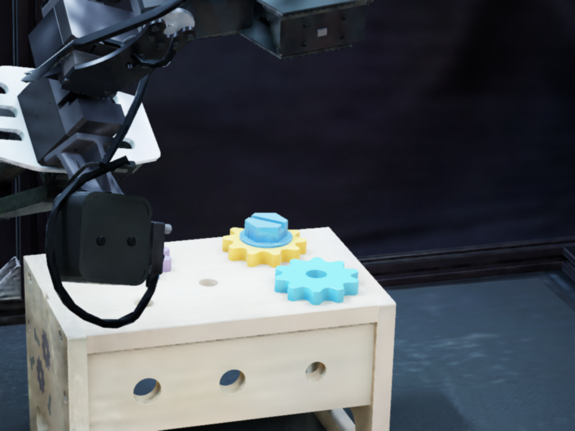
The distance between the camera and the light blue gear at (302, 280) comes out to 4.3 feet.
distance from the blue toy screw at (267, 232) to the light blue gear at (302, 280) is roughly 0.2 feet
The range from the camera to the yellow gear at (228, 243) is 4.5 feet.
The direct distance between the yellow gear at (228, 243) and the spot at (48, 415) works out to 0.5 feet.
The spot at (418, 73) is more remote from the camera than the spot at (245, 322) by 1.1 feet.
